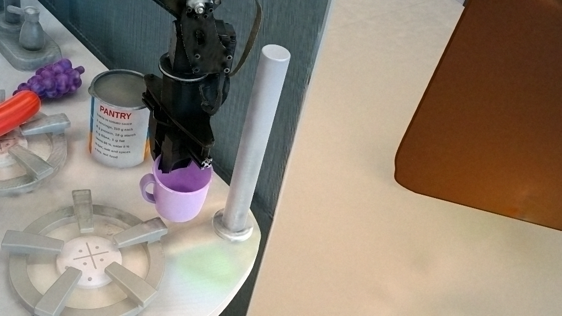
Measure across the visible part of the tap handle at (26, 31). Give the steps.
True span ~ 4.8 cm
Endpoints: (23, 8), (30, 50)
Apparent span = sqrt((30 - 23)**2 + (50 - 8)**2) = 43 px
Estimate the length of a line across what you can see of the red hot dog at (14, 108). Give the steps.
True span ~ 2.6 cm
Endpoints: (8, 99), (23, 122)
Apparent span = sqrt((23 - 8)**2 + (122 - 99)**2) = 27 px
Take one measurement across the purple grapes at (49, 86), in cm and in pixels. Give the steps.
True span ~ 3.5 cm
Endpoints: (42, 67), (54, 97)
Apparent span = sqrt((54 - 42)**2 + (97 - 67)**2) = 32 px
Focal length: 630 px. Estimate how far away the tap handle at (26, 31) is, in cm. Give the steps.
Depth = focal length * true span / apparent span = 630 * 4.8 / 43 = 70.3 cm
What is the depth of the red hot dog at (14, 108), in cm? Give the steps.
Depth = focal length * true span / apparent span = 630 * 2.6 / 27 = 60.7 cm
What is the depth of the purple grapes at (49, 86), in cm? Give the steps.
Depth = focal length * true span / apparent span = 630 * 3.5 / 32 = 68.9 cm
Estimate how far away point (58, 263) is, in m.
0.532
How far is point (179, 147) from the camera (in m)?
0.526
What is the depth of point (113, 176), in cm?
63.5
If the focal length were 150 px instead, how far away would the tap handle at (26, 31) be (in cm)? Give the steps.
Depth = focal length * true span / apparent span = 150 * 4.8 / 43 = 16.7 cm
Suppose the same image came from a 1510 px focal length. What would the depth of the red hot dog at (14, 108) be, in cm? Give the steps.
Depth = focal length * true span / apparent span = 1510 * 2.6 / 27 = 145.4 cm
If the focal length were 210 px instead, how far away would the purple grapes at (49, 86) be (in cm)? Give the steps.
Depth = focal length * true span / apparent span = 210 * 3.5 / 32 = 23.0 cm
